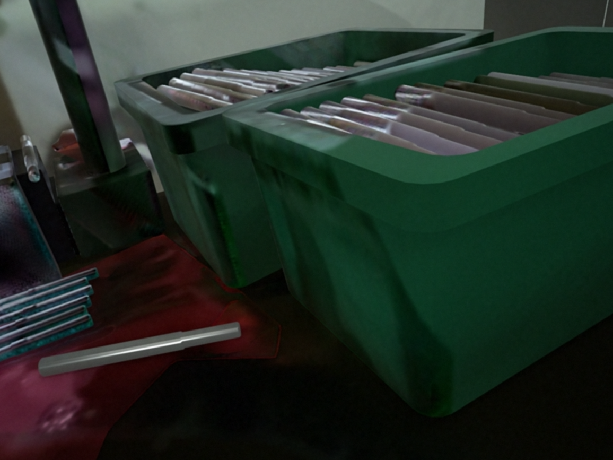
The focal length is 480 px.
Query: Give me the range from the camera to the rod located at column 110, row 356. Report lengths in inches. Round it. Spell it out.
Result: Twelve inches
Query: Does the camera see point column 52, row 383 at a greater distance than point column 49, row 269?
Result: Nope
Query: point column 349, row 267 vs point column 573, row 139, which is further away
Result: Point column 349, row 267
Query: I need to know: is point column 131, row 173 over 26 inches from the camera?
Result: Nope
